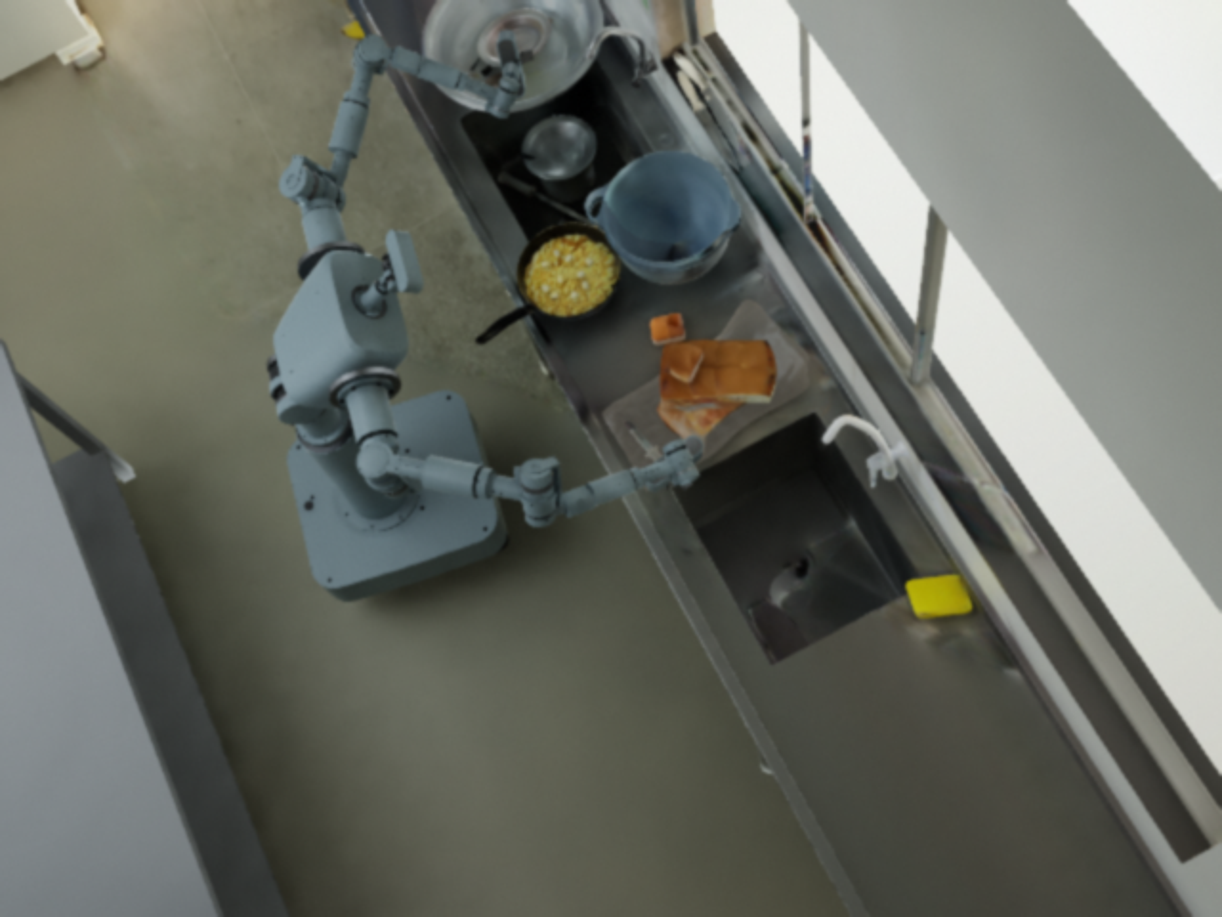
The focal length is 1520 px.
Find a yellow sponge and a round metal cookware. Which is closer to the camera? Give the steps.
Yellow sponge: at (927, 595), depth ≈ 350.2 cm
Round metal cookware: at (548, 146), depth ≈ 428.6 cm
Compare the depths: 350.2 < 428.6
Closer: yellow sponge
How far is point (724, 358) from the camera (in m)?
3.716
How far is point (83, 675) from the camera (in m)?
3.740
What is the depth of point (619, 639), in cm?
450.7
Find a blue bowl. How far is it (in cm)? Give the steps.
Pixel: (686, 195)
Edge pixels: (616, 248), (718, 170)
Span in pixels = √((718 − 616)² + (248 − 170)²) = 128 px
Real span ≈ 31.9 cm
Distance = focal length × real span / span in pixels = 1520 × 31.9 / 128 = 378.8 cm
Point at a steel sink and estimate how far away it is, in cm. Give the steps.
Pixel: (770, 535)
Edge pixels: (746, 447), (847, 625)
Span in pixels = √((847 − 746)² + (625 − 447)²) = 205 px
Real span ≈ 52.7 cm
Distance = focal length × real span / span in pixels = 1520 × 52.7 / 205 = 390.8 cm
